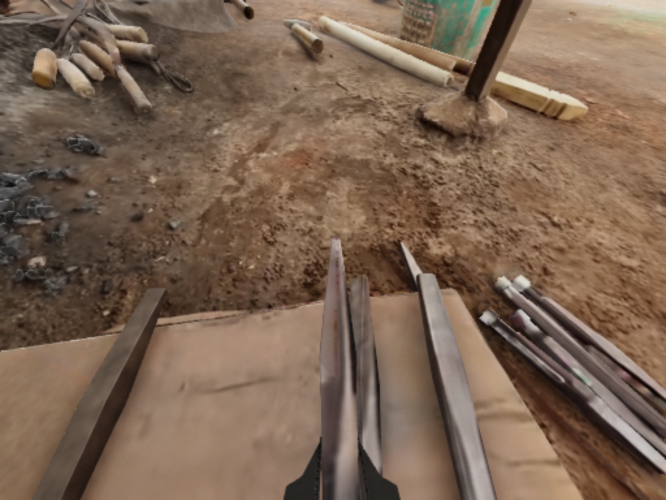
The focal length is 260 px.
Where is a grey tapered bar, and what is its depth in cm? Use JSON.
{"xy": [334, 473], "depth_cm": 11.3}
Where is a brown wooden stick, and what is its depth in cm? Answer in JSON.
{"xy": [411, 50], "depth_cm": 85.8}
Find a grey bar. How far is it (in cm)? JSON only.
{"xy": [120, 382], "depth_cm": 17.5}
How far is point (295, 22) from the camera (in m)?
1.016
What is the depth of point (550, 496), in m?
0.151
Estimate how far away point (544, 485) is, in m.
0.155
